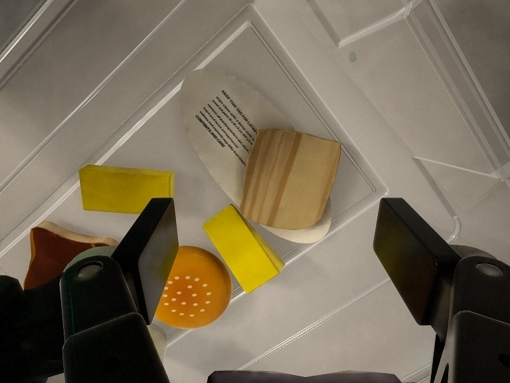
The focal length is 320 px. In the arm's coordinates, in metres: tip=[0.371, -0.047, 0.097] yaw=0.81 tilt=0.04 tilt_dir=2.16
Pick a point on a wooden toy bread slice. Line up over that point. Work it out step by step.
Wooden toy bread slice: at (272, 186)
Spot straight below the gripper: (264, 155)
Gap right in the picture ~ 0.005 m
Gap up in the picture ~ -0.021 m
Picture right, in the arm's axes = (cos(yaw), sin(yaw)) = (cos(0.81), sin(0.81)) = (0.689, 0.724)
Picture up, in the arm's axes = (-sin(yaw), cos(yaw)) = (-0.724, 0.689)
Move = gap right * picture right + gap up * picture up = 0.005 * (0.689, 0.724) + (-0.021) * (-0.724, 0.689) = (0.019, -0.011) m
Goal = tip + move = (0.371, -0.047) + (0.019, -0.011) = (0.390, -0.058) m
Distance to move = sqrt(0.019**2 + (-0.011)**2) = 0.022 m
Lined up already (within 0.02 m)? 0.022 >= 0.02, so no
